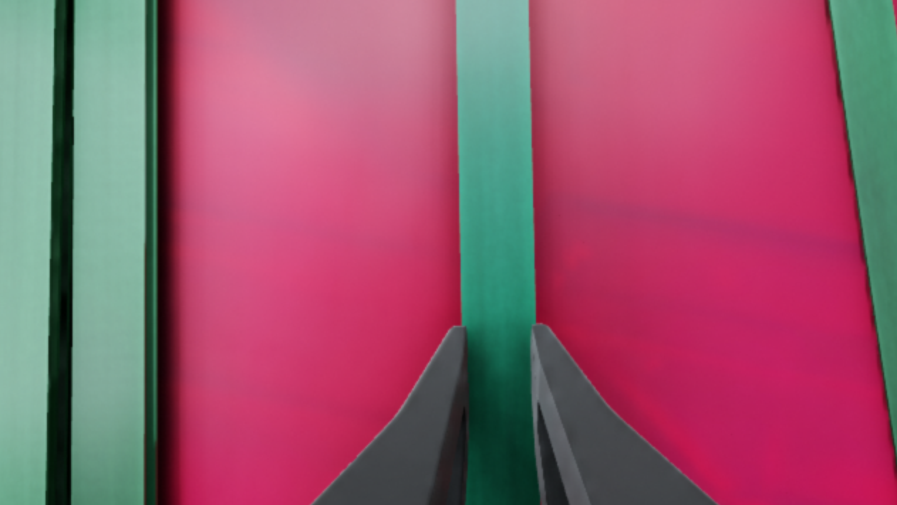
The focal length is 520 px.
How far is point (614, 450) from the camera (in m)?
0.063
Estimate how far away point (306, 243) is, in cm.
12.6
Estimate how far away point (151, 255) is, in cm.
11.7
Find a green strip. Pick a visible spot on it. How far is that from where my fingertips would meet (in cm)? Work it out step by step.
Where the fingertips would meet: pixel (499, 348), depth ≈ 10.9 cm
Green strip: pixel (503, 477), depth ≈ 10.8 cm
Forward = object depth - fingertip depth = 10.8 - 10.9 = -0.1 cm
Right of the fingertips ≈ 0.1 cm
Down from the fingertips ≈ 2.7 cm
Straight-line distance = √(forward² + right² + down²) = √((-0.1)² + 0.1² + 2.7²) = 2.7 cm
